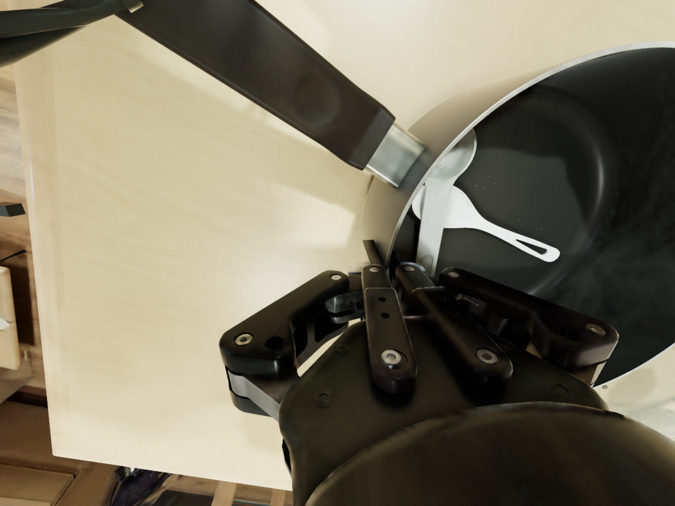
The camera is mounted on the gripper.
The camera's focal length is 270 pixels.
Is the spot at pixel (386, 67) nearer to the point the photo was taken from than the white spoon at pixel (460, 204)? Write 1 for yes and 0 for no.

1

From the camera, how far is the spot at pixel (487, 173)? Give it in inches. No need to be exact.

Roughly 8 inches.

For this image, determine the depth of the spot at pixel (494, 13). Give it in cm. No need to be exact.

The spot at pixel (494, 13) sits about 17 centimeters away.

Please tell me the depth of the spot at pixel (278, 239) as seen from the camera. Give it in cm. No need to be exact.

23 centimeters or so.

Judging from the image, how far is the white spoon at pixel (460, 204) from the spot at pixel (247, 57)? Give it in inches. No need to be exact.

7 inches

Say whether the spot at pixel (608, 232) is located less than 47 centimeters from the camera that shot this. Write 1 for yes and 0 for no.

1

